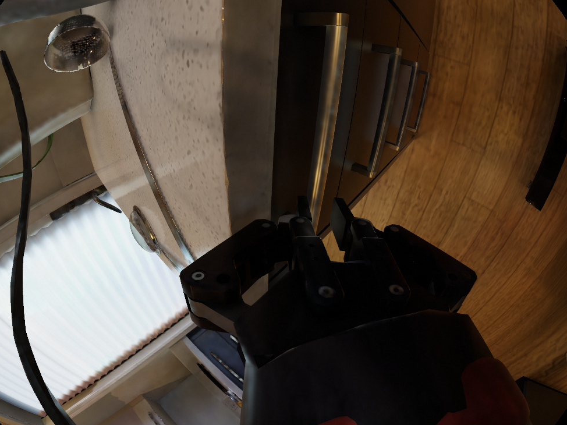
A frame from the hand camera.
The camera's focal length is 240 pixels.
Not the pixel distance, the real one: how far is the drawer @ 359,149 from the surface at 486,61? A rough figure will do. approx 30in
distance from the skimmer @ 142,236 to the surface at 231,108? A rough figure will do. It comes to 9in.
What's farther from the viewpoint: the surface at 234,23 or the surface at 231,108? The surface at 231,108 sits farther back.
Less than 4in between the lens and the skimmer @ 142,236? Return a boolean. False
